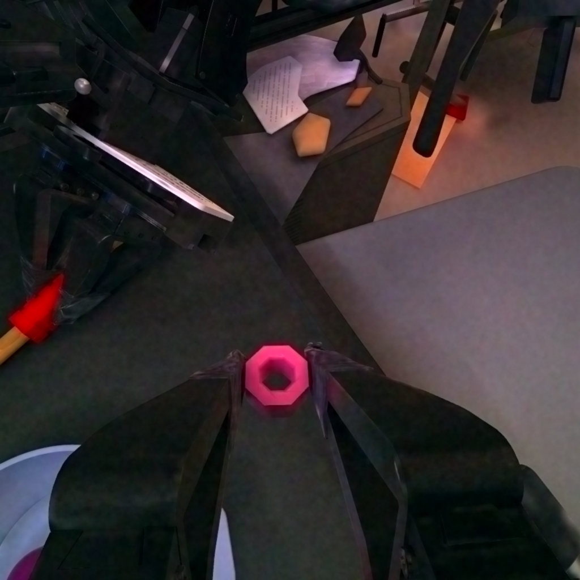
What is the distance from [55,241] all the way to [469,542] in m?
0.29

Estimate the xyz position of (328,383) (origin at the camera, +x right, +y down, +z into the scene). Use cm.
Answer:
(1.1, 2.6, 12.3)

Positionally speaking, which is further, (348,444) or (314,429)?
(314,429)

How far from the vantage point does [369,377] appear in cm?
11.3

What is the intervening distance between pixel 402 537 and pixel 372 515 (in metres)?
0.03

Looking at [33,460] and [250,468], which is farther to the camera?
[250,468]

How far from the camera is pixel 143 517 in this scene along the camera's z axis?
7.0 centimetres

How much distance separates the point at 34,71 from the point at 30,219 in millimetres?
119

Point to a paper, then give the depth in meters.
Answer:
(272, 102), 0.569 meters

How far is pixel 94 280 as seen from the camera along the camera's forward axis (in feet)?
0.84

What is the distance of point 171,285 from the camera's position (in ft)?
1.01

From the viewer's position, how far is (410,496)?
2.80 inches

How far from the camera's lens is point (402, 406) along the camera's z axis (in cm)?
9.2

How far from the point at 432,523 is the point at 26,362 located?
0.28 m

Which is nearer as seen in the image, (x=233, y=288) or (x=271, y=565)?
(x=271, y=565)

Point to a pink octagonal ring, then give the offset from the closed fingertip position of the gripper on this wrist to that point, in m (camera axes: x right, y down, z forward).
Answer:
(272, 359), offset (-0.001, -0.001, -0.007)

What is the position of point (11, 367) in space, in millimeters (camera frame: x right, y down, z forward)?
(-175, 49, 276)

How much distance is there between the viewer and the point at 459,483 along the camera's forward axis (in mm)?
72

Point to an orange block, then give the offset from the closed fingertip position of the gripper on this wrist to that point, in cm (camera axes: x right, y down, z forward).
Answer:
(307, 136), offset (2.5, -20.5, 37.2)

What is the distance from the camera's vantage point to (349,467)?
0.11m
